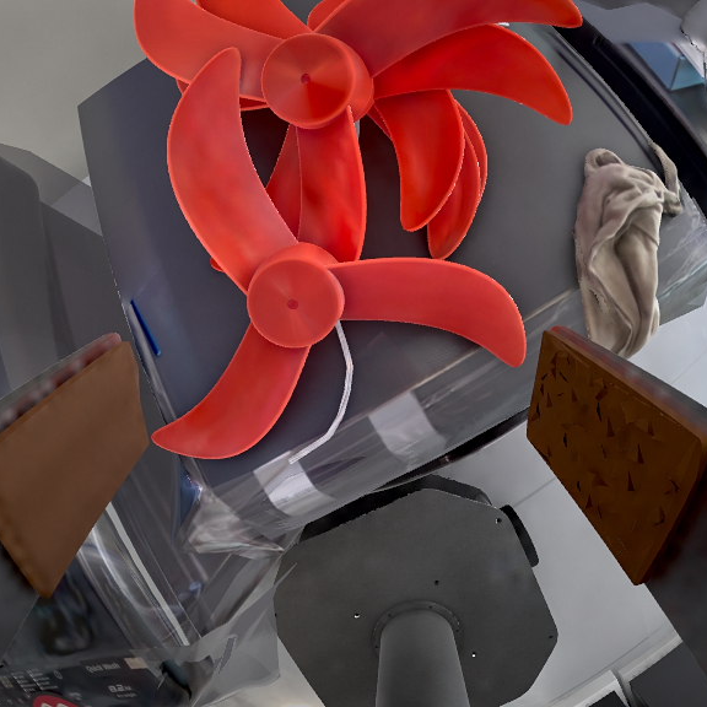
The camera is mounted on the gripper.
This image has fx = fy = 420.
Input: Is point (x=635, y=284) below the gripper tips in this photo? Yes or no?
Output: no
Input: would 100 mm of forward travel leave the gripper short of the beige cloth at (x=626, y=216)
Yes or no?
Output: yes
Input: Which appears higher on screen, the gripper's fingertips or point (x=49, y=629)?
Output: the gripper's fingertips
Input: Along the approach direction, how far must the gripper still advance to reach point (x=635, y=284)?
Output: 223 mm
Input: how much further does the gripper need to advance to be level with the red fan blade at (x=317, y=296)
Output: 203 mm
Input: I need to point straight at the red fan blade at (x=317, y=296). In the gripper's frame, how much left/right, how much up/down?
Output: left 12 mm, down 21 mm
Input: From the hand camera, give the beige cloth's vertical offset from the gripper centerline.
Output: up 50 mm
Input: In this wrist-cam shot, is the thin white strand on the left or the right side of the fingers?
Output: right
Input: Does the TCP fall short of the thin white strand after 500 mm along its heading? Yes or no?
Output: no
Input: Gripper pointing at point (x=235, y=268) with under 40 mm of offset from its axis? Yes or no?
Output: no
